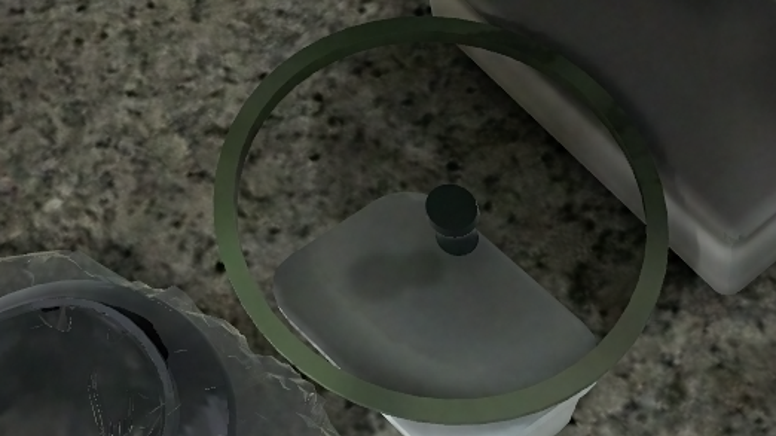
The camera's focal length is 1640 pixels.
The width across the glass pot lid at pixel x=400, y=223 works out to 0.175 meters.
